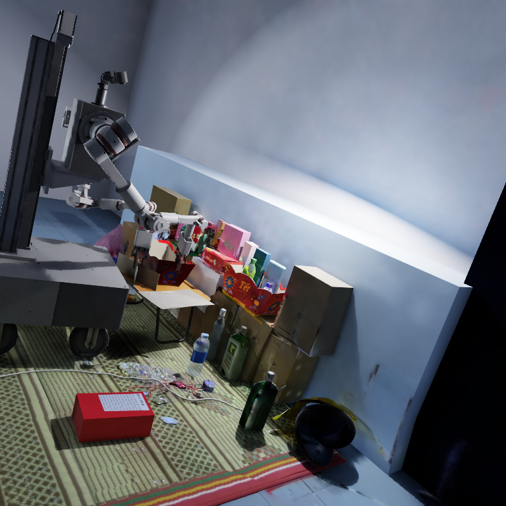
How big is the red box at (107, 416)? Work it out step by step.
Actual size ≈ 28.7 cm
Opposite edges: (72, 418), (154, 414)
Size in the image = sqrt((154 - 72)^2 + (418 - 414)^2) = 82 px
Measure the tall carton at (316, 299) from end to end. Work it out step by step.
Actual size ≈ 37.5 cm
Opposite edges: (299, 349), (326, 272)
Size in the image = sqrt((326 - 299)^2 + (349 - 272)^2) = 82 px
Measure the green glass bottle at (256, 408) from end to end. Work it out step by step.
Actual size ≈ 22.1 cm
Opposite edges: (248, 430), (268, 381)
Size in the image = sqrt((268 - 248)^2 + (430 - 381)^2) = 53 px
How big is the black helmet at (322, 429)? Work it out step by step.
Actual size ≈ 23.7 cm
Opposite edges: (301, 451), (342, 410)
Size in the image = sqrt((342 - 301)^2 + (451 - 410)^2) = 58 px
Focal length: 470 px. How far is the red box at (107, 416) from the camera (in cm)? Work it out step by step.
Depth = focal length * actual size / size in the image = 470 * 28.7 / 82 = 164.5 cm
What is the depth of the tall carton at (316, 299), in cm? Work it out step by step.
Depth = focal length * actual size / size in the image = 470 * 37.5 / 82 = 214.9 cm
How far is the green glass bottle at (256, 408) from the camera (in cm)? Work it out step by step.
Depth = focal length * actual size / size in the image = 470 * 22.1 / 53 = 196.0 cm
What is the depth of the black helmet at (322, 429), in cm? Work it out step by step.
Depth = focal length * actual size / size in the image = 470 * 23.7 / 58 = 192.1 cm
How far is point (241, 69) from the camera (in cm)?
353.8
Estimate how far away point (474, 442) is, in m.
1.78
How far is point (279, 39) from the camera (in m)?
3.25
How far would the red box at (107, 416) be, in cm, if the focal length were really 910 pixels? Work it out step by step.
Depth = focal length * actual size / size in the image = 910 * 28.7 / 82 = 318.5 cm
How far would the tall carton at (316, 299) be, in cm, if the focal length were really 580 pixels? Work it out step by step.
Depth = focal length * actual size / size in the image = 580 * 37.5 / 82 = 265.2 cm
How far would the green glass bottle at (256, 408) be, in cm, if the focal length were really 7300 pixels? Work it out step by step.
Depth = focal length * actual size / size in the image = 7300 * 22.1 / 53 = 3044.0 cm
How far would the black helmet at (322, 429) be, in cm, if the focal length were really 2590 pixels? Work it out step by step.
Depth = focal length * actual size / size in the image = 2590 * 23.7 / 58 = 1058.3 cm
